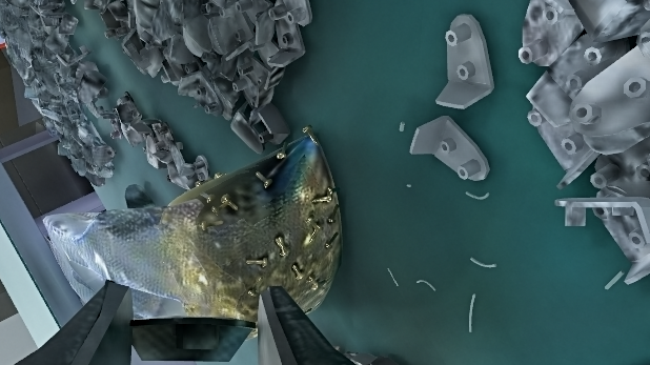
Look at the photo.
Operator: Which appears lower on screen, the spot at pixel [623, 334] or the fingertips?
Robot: the spot at pixel [623, 334]
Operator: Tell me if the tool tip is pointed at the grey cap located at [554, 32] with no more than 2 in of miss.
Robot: no
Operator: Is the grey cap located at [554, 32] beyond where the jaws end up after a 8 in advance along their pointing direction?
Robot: no
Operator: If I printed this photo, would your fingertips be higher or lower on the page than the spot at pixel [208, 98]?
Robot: lower
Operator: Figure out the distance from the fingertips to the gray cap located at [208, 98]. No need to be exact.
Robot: 10 in
